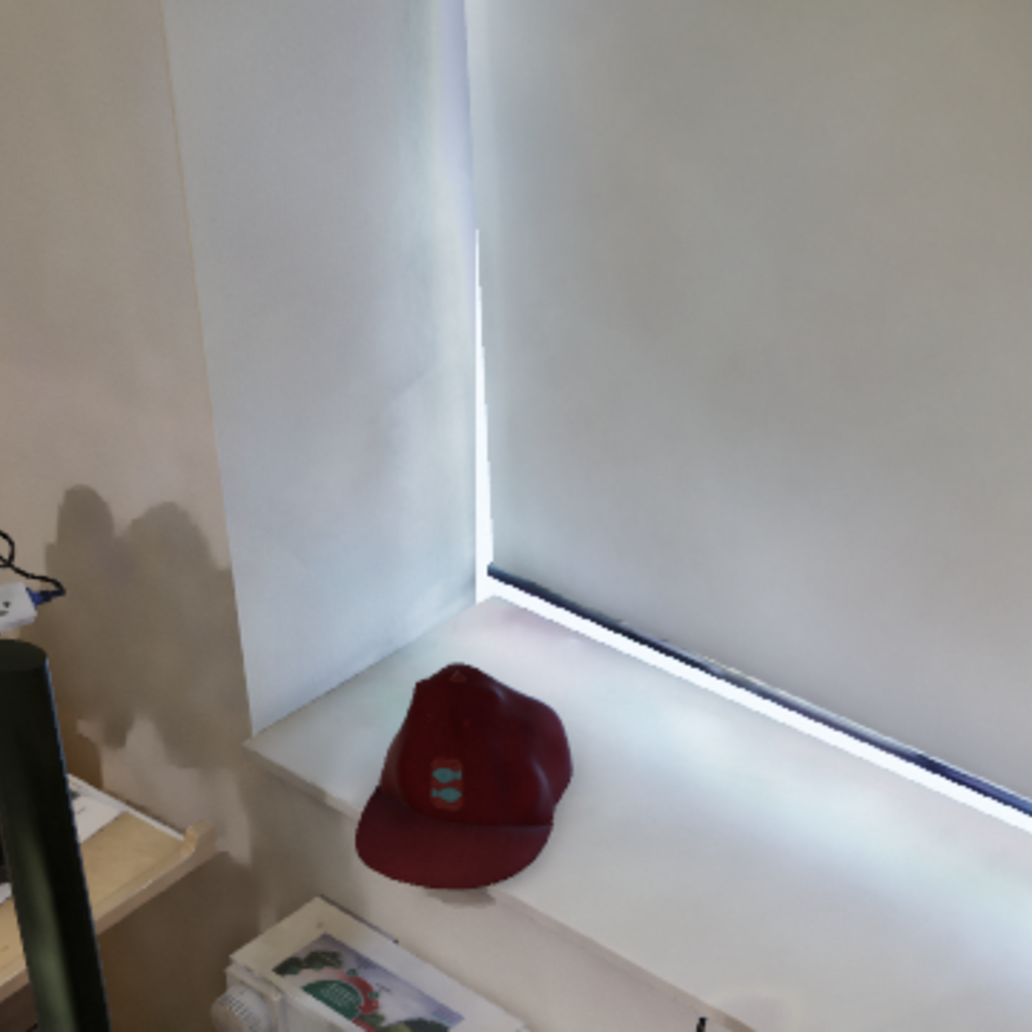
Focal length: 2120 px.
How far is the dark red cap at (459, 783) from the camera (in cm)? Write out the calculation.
Real size ~ 18.0 cm
Edge pixels: (387, 754), (553, 822)
Apparent size = sqrt((553 - 387)**2 + (822 - 754)**2) = 179 px
Depth = focal length * real size / apparent size = 2120 * 18.0 / 179 = 213.2 cm
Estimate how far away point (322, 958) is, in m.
2.19
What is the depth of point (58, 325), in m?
2.20
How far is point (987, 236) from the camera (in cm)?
181.4
